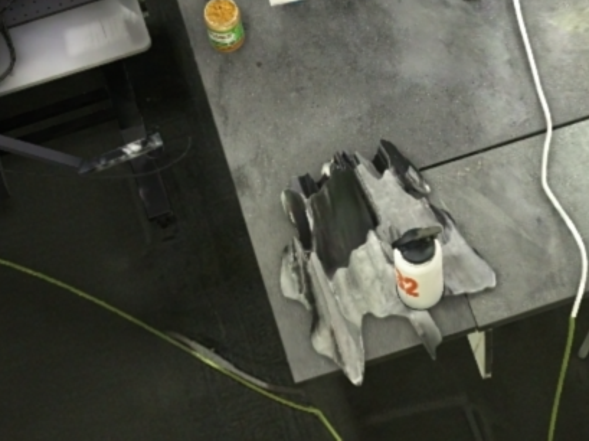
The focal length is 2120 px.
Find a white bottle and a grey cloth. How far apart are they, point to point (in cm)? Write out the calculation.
White bottle: at (416, 290), depth ≈ 409.7 cm
Grey cloth: at (344, 267), depth ≈ 423.1 cm
Gap in the image plane ≈ 14.8 cm
Depth gap = 423.1 - 409.7 = 13.4 cm
Total distance = √(gap in the image plane² + depth gap²) = √(14.8² + 13.4²) = 20.0 cm
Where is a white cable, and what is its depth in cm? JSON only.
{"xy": [582, 283], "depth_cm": 419.8}
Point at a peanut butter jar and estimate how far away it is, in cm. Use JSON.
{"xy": [219, 15], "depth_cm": 439.8}
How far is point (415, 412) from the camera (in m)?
5.089
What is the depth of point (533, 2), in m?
4.516
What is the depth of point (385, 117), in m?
4.395
